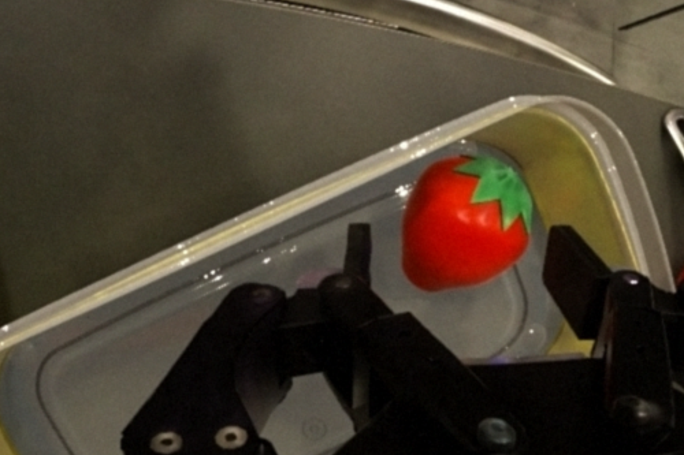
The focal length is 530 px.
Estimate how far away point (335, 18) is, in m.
0.197
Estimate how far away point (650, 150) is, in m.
0.244
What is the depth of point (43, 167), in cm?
16.1
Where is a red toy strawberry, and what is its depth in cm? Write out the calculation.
Position in the image: (467, 208)
Opposite edges: (464, 288), (469, 154)
Apparent size = √((469 - 464)² + (288 - 154)²) = 134 px
Actual size ≈ 4.4 cm
Depth = focal length × actual size / apparent size = 530 × 4.4 / 134 = 17.4 cm
